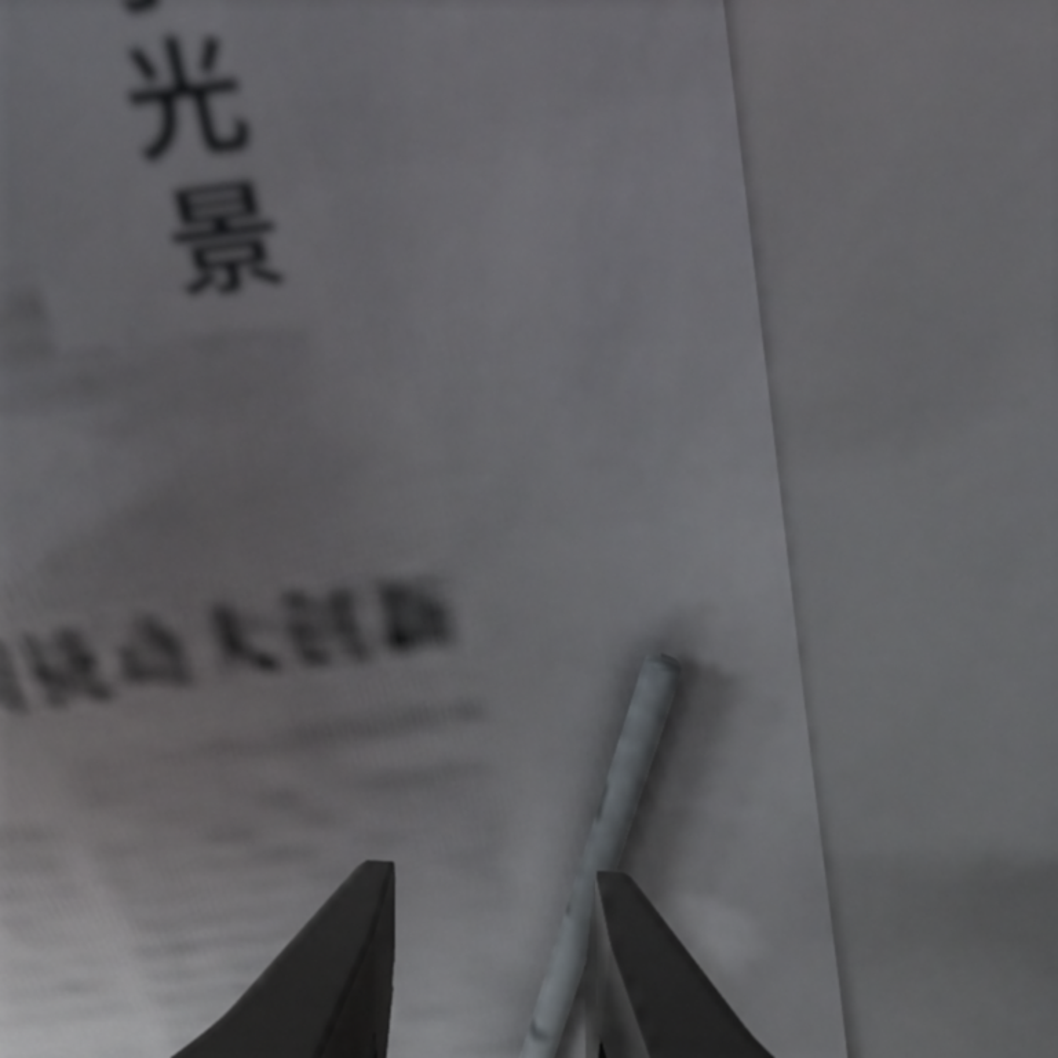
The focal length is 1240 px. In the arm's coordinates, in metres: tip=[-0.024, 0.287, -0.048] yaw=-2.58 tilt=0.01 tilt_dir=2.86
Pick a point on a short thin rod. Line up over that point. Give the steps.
Short thin rod: at (639, 729)
Where the gripper would land: (499, 709)
Gap right in the image ≈ 0.016 m
Gap up in the image ≈ 0.002 m
Image right, in the arm's axes = (cos(yaw), sin(yaw)) = (cos(-2.58), sin(-2.58)) = (-0.846, -0.533)
Image up, in the arm's axes = (-sin(yaw), cos(yaw)) = (0.533, -0.846)
Move = gap right · image right + gap up · image up = 0.016 · (-0.846, -0.533) + 0.002 · (0.533, -0.846) = (-0.012, -0.010) m
Target = tip + move = (-0.024, 0.287) + (-0.012, -0.010) = (-0.036, 0.277) m
Distance to move = √((-0.012)² + (-0.010)²) = 0.016 m
Lined up already (within 0.02 m)? 0.016 < 0.02, so yes
